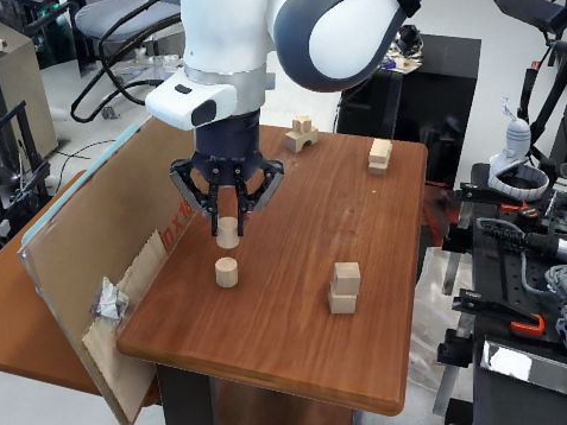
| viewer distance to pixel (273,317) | 735 mm. |
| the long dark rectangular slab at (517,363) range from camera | 699 mm. |
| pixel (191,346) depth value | 694 mm. |
